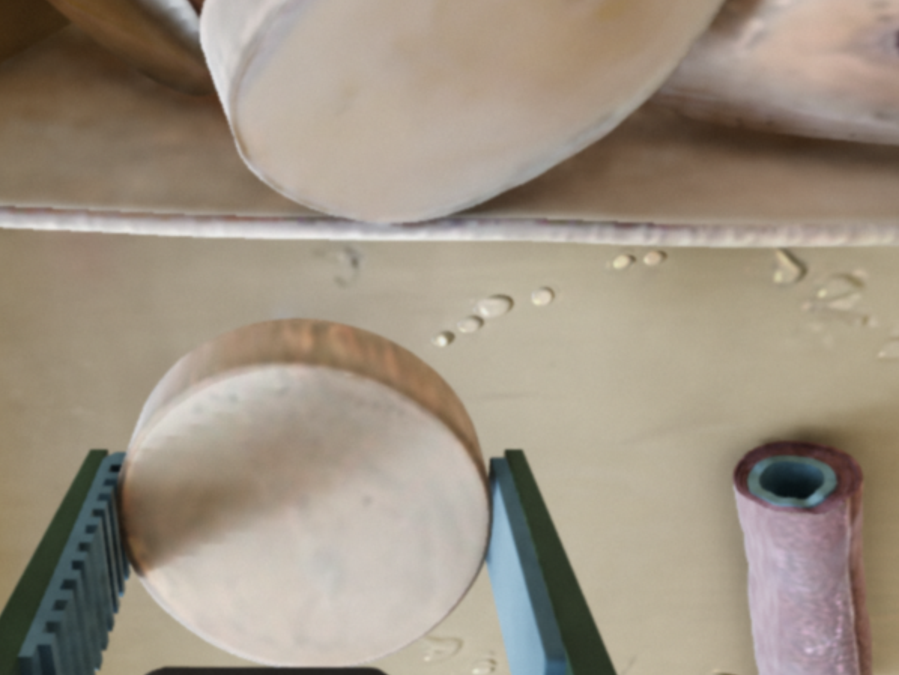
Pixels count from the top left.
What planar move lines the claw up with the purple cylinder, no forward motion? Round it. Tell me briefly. About 0.14 m to the right and 0.08 m down.
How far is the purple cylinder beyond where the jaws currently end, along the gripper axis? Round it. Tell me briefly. Estimated 0.04 m.
